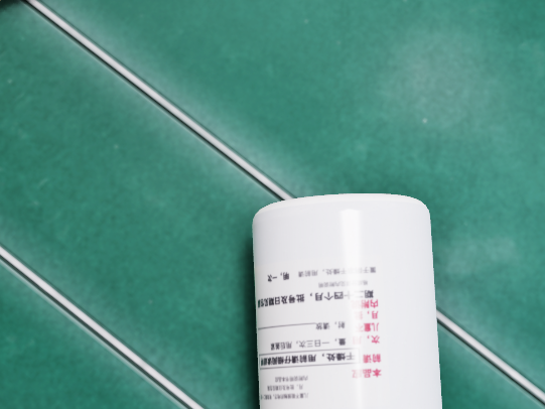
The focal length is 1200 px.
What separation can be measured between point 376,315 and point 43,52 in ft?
0.323

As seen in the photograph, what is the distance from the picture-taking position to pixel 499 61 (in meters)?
0.256

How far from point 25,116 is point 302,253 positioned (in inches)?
3.04

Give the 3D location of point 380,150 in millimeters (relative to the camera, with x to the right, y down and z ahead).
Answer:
(23, -12, 255)

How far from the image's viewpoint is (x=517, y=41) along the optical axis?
0.257m

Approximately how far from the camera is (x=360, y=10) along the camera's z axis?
260mm

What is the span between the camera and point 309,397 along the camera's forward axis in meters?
0.215

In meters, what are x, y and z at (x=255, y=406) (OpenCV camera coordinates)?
(-0.004, 0.042, 0.249)

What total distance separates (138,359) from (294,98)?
0.064 meters

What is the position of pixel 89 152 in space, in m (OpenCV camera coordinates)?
(-0.039, -0.011, 0.259)

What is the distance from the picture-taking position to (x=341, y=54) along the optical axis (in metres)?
0.259

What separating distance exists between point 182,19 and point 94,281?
0.196ft

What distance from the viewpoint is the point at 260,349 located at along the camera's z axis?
0.745ft

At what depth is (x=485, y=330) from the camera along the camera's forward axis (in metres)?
0.248

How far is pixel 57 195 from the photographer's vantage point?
258mm

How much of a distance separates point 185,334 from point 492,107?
0.266 ft

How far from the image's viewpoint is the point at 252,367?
25.0 cm
